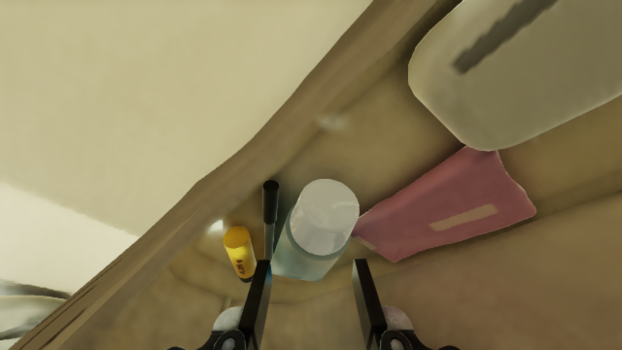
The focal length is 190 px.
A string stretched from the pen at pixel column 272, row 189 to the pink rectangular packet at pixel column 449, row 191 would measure 7.8 centimeters.
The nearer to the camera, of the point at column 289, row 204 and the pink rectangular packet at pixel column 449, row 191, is the pink rectangular packet at pixel column 449, row 191.
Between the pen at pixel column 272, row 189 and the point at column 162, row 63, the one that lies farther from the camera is the pen at pixel column 272, row 189.
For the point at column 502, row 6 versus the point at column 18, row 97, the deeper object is the point at column 18, row 97.
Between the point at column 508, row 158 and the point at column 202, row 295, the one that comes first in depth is the point at column 508, row 158.
